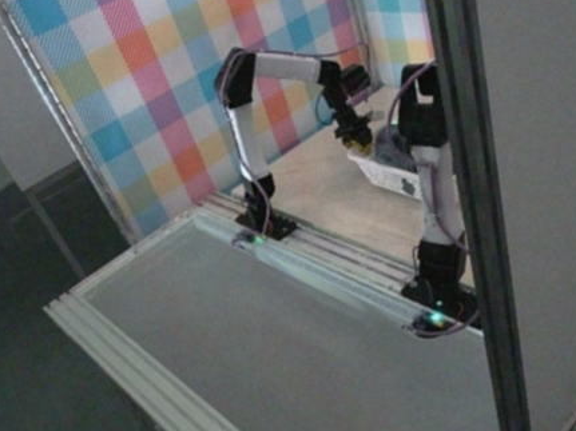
Can you tell how far the white plastic basket at <381, 168> is from the camera? No need to be exact.
approximately 1.5 meters
Identify whichever of the surface at <492, 40> and the surface at <390, 202> lies farther from the camera.
the surface at <390, 202>
Which has the larger distance to the camera, the surface at <194, 71> or the surface at <524, 158>?
the surface at <194, 71>
What's the camera's distance to the surface at <573, 144>? No need to be exact.
approximately 0.7 meters
Report the depth value at the surface at <7, 126>. No need to be exact.
approximately 2.4 meters
How far does the camera sit from the surface at <409, 15>? No need to be exact.
approximately 2.0 meters
Measure the straight-line distance from the white plastic basket at <381, 168> to the surface at <194, 71>. No need to be exact.
approximately 0.6 meters
Give an estimate of the distance between the surface at <390, 202> and the surface at <524, 158>. No need to be exact.
approximately 0.9 meters
